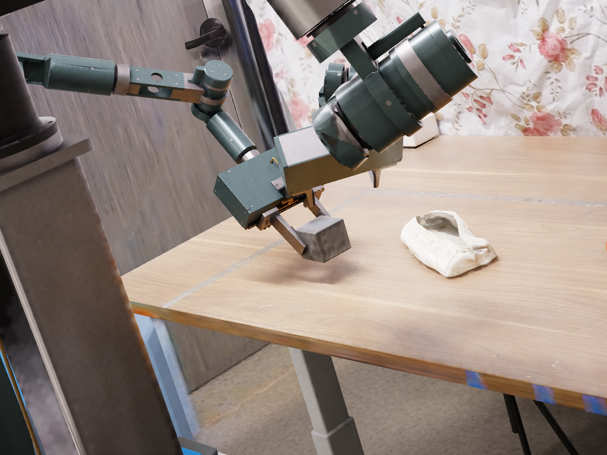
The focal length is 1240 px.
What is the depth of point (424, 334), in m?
1.577
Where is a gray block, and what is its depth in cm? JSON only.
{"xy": [331, 234], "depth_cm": 180.8}
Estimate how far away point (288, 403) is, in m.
3.478
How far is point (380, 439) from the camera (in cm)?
314.1
